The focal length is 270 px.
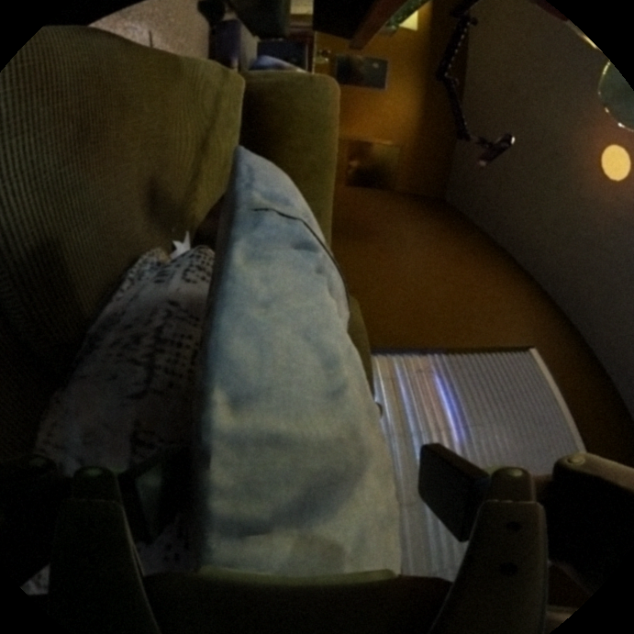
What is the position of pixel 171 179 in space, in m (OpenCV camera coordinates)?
(-0.219, -0.209, 0.335)

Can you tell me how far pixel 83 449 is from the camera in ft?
0.41

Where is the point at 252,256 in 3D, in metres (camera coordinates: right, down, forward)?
(-0.028, -0.026, 0.114)

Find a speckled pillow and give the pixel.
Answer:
(118, 297)

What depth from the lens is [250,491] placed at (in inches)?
2.68

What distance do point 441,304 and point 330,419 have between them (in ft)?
5.62

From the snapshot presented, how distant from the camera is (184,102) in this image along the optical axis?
29.9 centimetres

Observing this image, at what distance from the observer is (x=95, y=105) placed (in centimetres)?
12.6

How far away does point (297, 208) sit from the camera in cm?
15.1

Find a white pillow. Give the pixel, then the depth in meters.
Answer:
(250, 499), 0.066 meters

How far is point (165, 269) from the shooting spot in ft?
0.83

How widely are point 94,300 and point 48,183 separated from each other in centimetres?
12.5

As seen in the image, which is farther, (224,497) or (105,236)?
(105,236)

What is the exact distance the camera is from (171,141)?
0.30 metres

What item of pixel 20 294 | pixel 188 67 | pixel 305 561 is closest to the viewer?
pixel 305 561

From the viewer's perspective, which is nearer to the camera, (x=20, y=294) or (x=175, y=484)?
(x=175, y=484)

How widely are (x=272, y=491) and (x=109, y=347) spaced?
0.670 ft

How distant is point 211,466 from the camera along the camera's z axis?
0.07 meters
